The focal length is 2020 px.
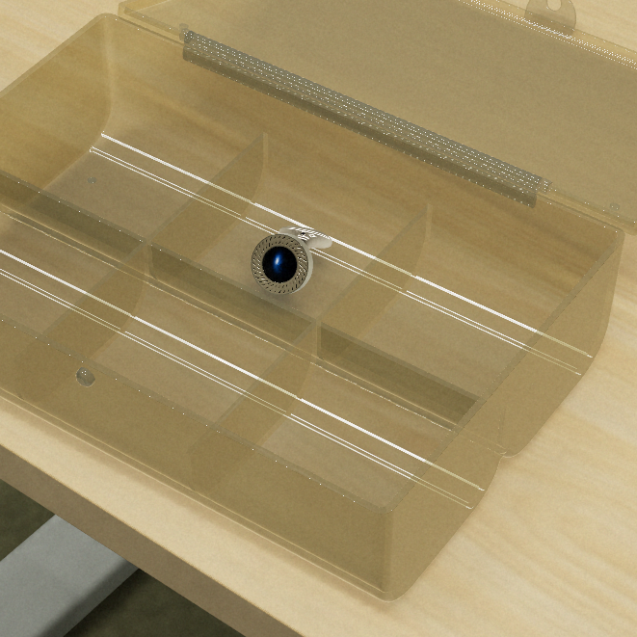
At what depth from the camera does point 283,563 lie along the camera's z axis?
1.706 ft

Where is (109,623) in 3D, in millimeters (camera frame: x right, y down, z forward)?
(-131, 191, 1262)

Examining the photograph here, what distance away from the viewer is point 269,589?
1.686 feet

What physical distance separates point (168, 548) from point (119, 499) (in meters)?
0.022

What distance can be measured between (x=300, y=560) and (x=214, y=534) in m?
0.024

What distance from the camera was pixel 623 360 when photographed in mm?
572

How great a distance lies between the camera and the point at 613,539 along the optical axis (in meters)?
0.526

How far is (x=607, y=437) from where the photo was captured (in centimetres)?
55.1

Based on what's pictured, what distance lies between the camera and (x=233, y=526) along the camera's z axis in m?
0.529

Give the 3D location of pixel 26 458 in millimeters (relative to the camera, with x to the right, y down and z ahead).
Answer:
(-79, 38, 546)

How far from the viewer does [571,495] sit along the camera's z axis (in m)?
0.536

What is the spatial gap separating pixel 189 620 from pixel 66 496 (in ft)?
2.414

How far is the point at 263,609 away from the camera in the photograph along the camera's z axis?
1.671ft

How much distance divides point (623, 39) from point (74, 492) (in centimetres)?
26.1
